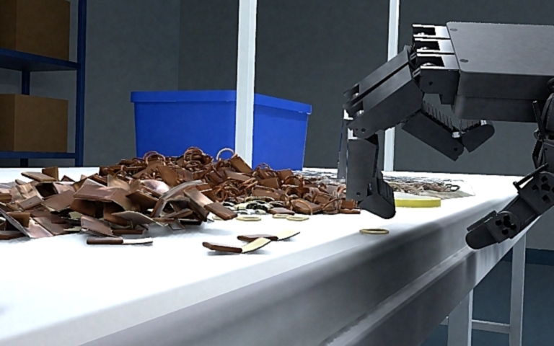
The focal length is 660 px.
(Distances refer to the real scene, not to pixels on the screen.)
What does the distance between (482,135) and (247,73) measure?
1039mm

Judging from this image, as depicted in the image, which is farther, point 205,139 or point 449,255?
point 205,139

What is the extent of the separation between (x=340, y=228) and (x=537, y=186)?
6.27 inches

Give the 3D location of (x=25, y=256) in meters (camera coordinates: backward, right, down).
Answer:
(-0.344, -0.131, 0.043)

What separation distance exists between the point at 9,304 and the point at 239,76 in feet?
4.25

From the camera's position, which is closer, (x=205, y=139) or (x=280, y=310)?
(x=280, y=310)

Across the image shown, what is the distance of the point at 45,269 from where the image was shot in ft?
1.02

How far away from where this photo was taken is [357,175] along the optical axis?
1.536ft

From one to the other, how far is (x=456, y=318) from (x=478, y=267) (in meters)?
0.62

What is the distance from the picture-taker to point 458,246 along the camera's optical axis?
687mm

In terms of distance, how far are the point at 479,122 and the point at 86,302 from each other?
1.151 ft

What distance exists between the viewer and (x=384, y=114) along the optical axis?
44.1 cm

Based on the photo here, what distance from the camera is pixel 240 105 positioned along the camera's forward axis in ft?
4.95

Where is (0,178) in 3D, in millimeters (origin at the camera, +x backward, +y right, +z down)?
(-1138, -476, 9)

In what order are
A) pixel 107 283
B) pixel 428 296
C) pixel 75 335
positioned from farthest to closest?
pixel 428 296 → pixel 107 283 → pixel 75 335

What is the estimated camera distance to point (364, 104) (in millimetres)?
452

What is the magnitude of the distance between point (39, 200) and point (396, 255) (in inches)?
9.85

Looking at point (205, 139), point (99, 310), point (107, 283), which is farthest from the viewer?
point (205, 139)

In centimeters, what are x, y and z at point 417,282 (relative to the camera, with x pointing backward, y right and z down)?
(-50.7, 10.8, 8.4)

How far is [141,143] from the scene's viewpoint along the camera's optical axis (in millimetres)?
2001

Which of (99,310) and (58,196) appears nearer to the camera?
(99,310)

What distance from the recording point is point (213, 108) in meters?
1.88

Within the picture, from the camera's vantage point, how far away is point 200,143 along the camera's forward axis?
191.1cm
